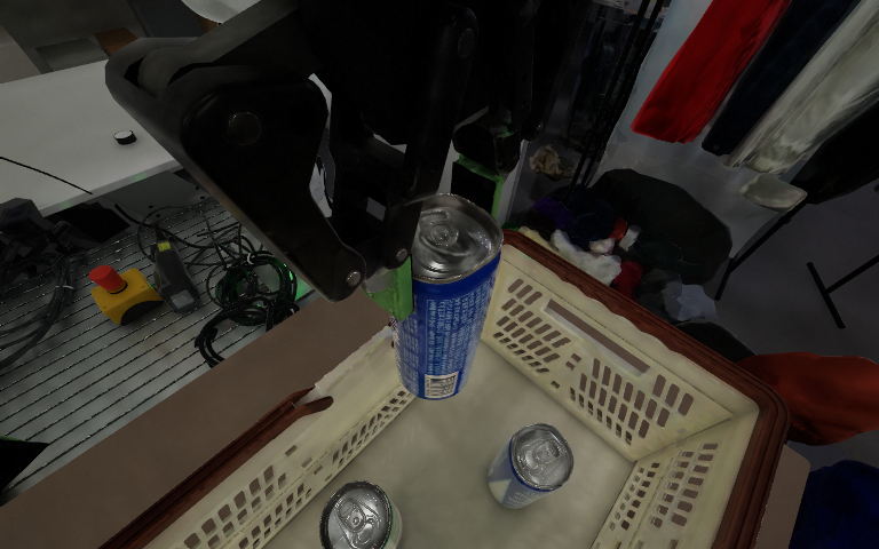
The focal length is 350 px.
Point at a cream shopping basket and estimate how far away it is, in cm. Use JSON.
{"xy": [752, 421], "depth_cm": 24.7}
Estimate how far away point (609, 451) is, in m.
0.41
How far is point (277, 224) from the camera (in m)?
0.06
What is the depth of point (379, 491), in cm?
26.6
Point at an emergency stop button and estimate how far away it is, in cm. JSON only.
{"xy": [124, 292], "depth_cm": 62.7}
